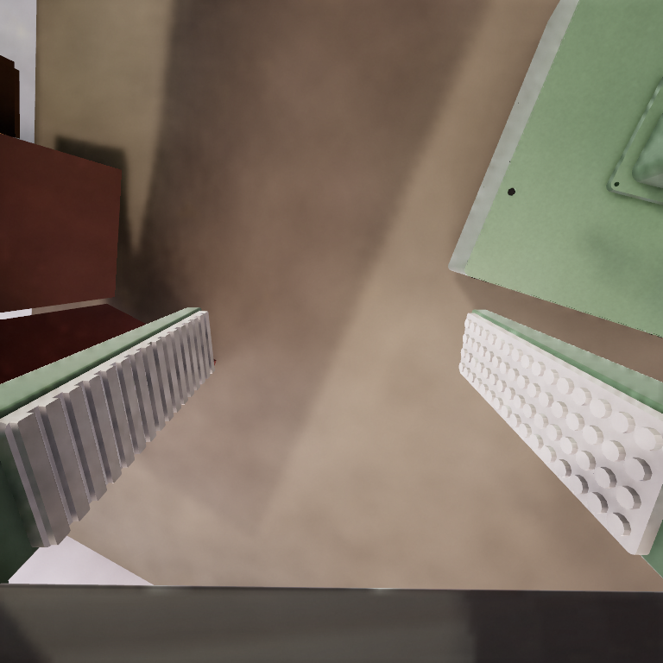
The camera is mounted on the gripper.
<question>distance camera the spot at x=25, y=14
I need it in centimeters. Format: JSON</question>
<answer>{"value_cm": 95.2}</answer>
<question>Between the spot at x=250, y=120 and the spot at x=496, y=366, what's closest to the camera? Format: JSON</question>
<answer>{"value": "spot at x=496, y=366"}</answer>
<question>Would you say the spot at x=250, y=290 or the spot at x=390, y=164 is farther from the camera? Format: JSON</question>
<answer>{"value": "spot at x=250, y=290"}</answer>
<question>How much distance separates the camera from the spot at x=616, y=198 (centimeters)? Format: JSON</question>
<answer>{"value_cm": 47.5}</answer>
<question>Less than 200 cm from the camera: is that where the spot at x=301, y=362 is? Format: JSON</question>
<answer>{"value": true}</answer>
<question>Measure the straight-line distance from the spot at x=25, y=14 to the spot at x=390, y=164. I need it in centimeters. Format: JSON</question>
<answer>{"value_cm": 122.2}</answer>
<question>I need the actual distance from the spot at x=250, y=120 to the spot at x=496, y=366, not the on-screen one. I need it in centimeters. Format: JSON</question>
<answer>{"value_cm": 105.4}</answer>
